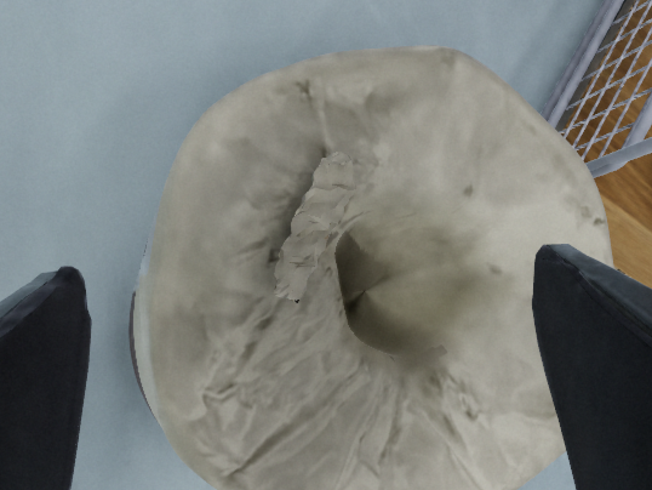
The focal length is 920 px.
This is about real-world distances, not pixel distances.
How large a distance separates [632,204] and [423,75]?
161mm

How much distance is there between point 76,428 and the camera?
0.473 ft

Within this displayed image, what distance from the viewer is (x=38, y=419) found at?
0.413ft

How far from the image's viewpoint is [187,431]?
0.20m

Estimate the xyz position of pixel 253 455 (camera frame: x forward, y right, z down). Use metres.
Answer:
(0.196, -0.015, 0.045)

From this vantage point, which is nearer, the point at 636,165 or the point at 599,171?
the point at 599,171

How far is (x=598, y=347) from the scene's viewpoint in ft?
0.40

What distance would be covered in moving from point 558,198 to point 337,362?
0.07 m

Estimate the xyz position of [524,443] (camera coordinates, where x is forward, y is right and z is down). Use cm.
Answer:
(20.5, 4.4, 4.4)

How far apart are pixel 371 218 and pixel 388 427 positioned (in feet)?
0.16

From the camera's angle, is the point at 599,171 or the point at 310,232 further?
the point at 599,171

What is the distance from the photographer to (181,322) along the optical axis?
0.638 ft

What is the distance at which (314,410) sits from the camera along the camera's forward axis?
0.20 meters

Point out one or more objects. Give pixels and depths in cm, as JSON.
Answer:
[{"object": "white wire shelf", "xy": [571, 72], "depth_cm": 35.0}, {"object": "cream paper roll", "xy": [389, 385], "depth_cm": 20.5}]

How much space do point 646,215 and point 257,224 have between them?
0.665 ft

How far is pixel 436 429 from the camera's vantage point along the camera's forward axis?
20.5 centimetres

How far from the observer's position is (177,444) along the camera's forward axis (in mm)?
201

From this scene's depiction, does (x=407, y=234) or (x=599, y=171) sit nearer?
(x=407, y=234)
